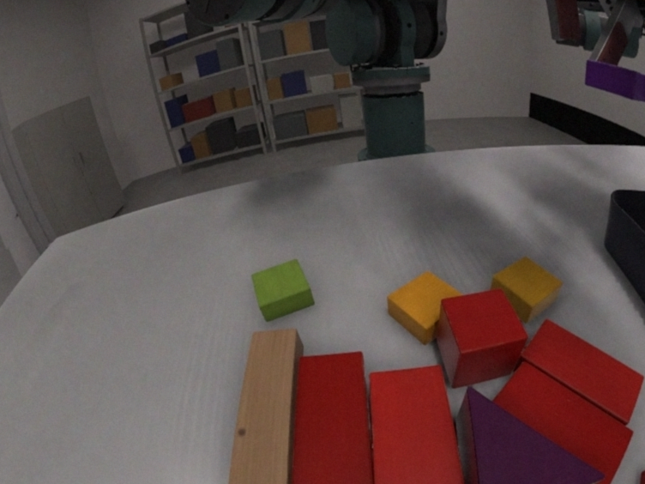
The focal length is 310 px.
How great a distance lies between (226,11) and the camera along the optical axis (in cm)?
14.5

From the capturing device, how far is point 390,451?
86mm

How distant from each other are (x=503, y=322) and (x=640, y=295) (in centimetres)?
12.0

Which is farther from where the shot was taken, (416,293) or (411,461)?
(416,293)

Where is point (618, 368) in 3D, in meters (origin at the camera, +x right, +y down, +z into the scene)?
(0.123, 0.054, 0.079)

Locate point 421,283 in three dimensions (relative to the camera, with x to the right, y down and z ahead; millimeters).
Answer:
(50, 21, 151)

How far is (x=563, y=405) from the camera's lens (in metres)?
0.079

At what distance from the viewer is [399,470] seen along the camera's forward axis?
8.0 centimetres

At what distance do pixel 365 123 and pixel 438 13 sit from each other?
0.699 feet

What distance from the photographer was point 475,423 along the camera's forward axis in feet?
0.244

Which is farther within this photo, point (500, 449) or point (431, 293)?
point (431, 293)

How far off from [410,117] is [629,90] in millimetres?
372

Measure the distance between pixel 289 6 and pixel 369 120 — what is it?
0.294 m

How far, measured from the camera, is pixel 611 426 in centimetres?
6.3

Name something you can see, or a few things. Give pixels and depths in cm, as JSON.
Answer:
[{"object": "yellow block", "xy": [414, 298], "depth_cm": 14.4}, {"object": "purple triangle block", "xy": [535, 462], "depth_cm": 5.8}, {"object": "red cube", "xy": [473, 341], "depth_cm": 10.0}, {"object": "wood plank", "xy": [262, 432], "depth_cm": 10.0}]

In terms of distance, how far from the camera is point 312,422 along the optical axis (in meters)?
0.103

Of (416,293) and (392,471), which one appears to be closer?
(392,471)

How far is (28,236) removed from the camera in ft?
1.251
